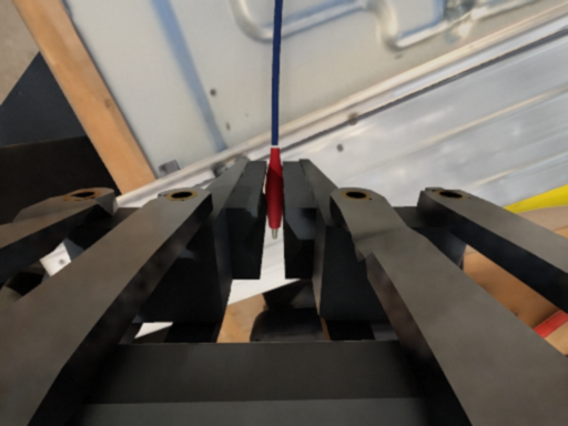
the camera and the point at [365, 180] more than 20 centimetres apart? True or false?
False
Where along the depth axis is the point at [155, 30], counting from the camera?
Roughly 11.0 centimetres
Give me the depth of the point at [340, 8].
Roughly 11.1 centimetres
